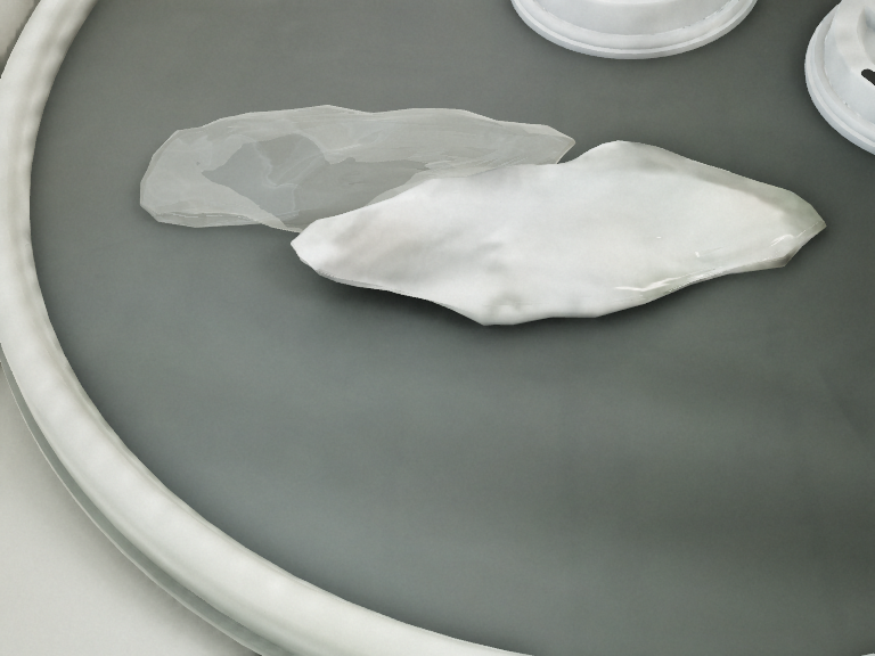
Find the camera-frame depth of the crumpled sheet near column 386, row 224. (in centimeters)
43.8
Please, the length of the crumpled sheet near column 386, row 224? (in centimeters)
19.8
